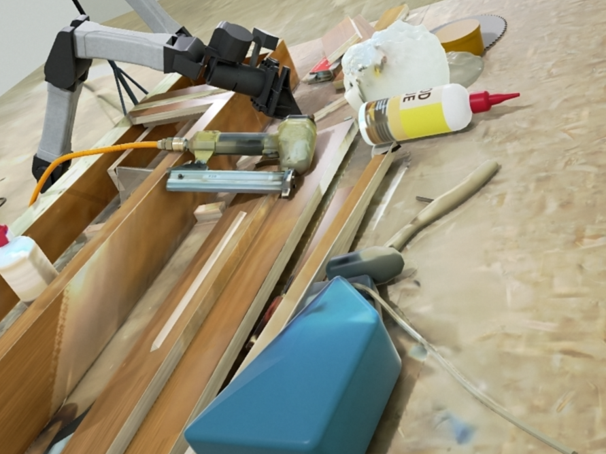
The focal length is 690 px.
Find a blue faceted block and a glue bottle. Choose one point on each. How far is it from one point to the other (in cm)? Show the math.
Blue faceted block: pixel (314, 397), depth ≈ 64.5 cm
Glue bottle: pixel (423, 111), depth ≈ 109.6 cm
Gap across the image ≈ 39.0 cm
Depth gap = 109.6 − 64.5 = 45.1 cm
Straight-line distance = √(gap across the image² + depth gap²) = √(39.0² + 45.1²) = 59.6 cm
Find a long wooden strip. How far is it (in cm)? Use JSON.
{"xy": [310, 276], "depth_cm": 90.8}
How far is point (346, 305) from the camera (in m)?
0.737
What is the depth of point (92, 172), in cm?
143.7
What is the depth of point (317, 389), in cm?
65.2
